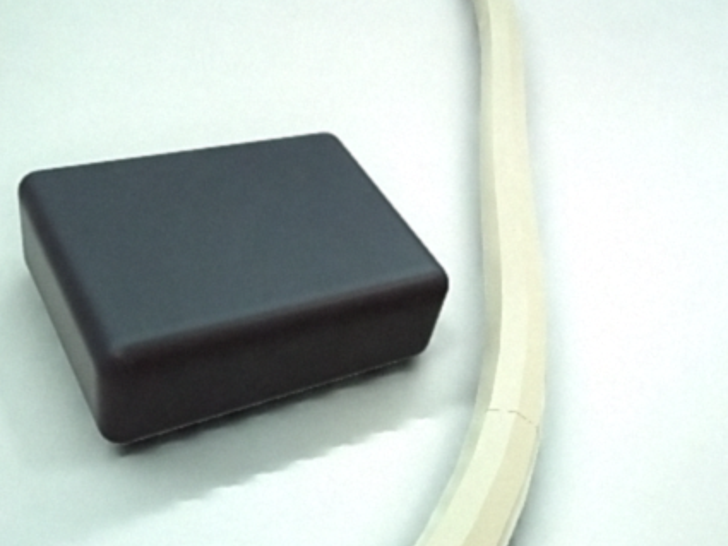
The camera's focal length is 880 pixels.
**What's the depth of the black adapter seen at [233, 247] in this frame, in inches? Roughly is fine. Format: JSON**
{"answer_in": 4}

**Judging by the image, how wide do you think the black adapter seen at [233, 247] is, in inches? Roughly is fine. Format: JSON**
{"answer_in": 2}

